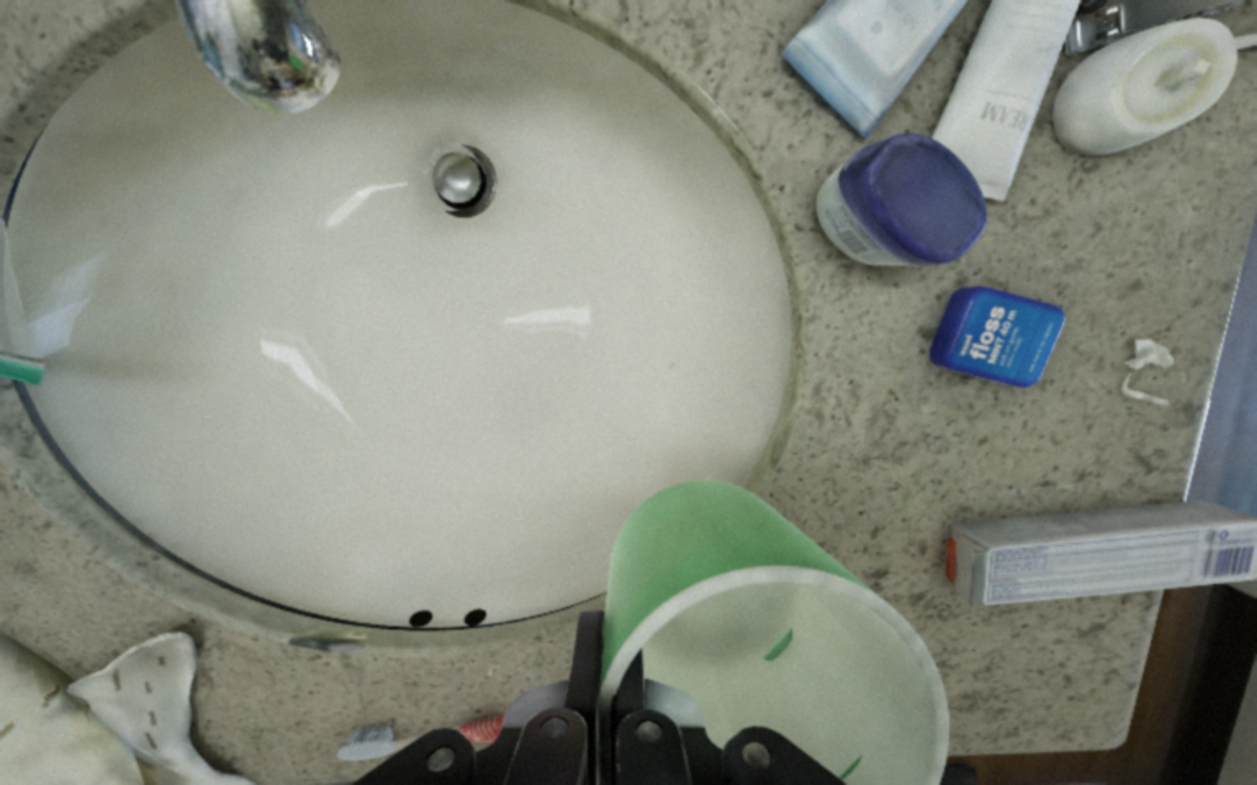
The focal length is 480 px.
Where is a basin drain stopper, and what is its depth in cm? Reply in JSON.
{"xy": [457, 180], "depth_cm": 35.6}
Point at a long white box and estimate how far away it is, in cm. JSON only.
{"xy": [973, 566], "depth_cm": 24.6}
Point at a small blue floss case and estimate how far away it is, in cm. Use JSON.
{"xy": [984, 337], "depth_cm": 23.3}
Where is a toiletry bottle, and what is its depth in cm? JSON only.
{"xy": [892, 221], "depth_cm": 18.2}
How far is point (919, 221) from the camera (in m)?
0.182
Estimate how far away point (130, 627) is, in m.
0.275
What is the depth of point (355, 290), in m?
0.366
